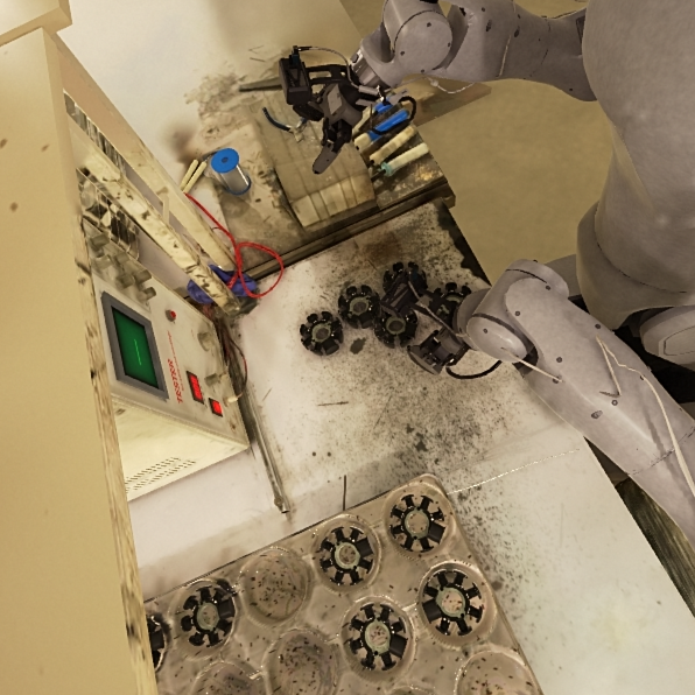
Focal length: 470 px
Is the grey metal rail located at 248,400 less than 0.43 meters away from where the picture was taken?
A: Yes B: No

B

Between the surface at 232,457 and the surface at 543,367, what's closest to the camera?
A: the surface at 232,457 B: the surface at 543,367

B

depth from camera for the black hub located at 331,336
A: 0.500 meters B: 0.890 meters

B

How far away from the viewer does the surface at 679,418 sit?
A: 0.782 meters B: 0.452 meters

B

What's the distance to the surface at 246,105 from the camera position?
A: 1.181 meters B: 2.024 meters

A

